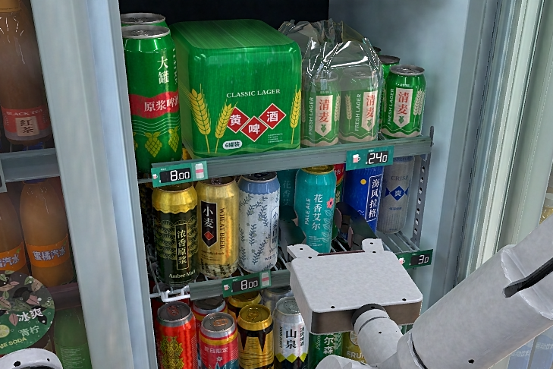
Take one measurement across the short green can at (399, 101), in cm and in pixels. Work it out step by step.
True size: about 6.4 cm
Edge pixels: (383, 100), (423, 104)
Size in pixels = sqrt((423 - 383)^2 + (104 - 100)^2) = 40 px
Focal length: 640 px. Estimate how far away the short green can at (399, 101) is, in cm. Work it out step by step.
Depth = focal length * true size / size in pixels = 640 * 6.4 / 40 = 102.4 cm
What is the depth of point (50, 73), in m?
0.679
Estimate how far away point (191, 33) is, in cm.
92.6
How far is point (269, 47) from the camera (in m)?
0.873
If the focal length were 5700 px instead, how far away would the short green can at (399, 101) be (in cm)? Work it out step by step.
Depth = focal length * true size / size in pixels = 5700 * 6.4 / 40 = 912.0 cm
